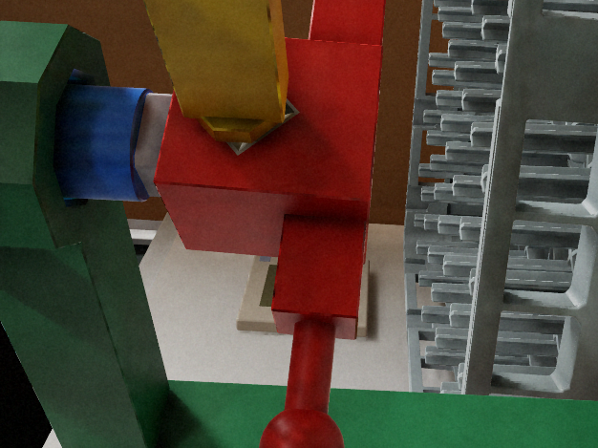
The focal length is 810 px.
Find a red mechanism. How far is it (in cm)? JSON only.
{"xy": [322, 240], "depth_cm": 11.5}
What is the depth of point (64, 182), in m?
0.122
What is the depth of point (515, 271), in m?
0.371
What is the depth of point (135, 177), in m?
0.122
